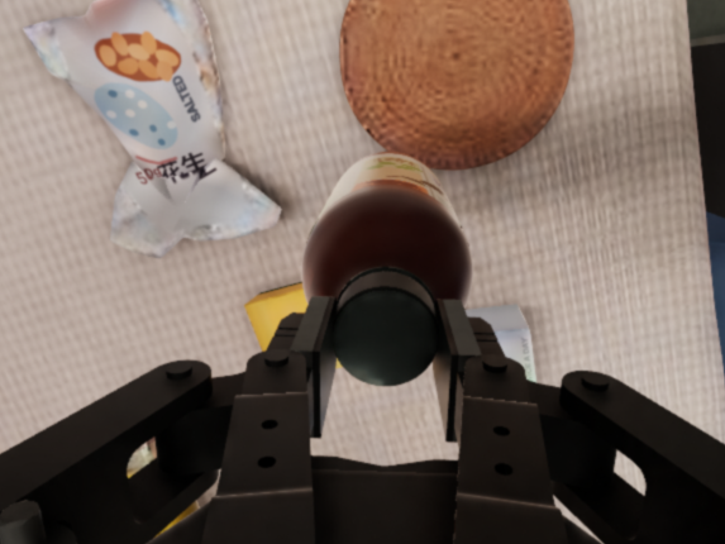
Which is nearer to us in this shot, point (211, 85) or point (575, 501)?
Point (575, 501), it seems.
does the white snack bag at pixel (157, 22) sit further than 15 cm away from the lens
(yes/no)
yes
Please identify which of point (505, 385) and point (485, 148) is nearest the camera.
Point (505, 385), by the look of it.
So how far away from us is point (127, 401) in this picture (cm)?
Somewhere near 10.1 cm.
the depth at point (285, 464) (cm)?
Around 7.6 cm.
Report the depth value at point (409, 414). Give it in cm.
It's 46.5 cm away.
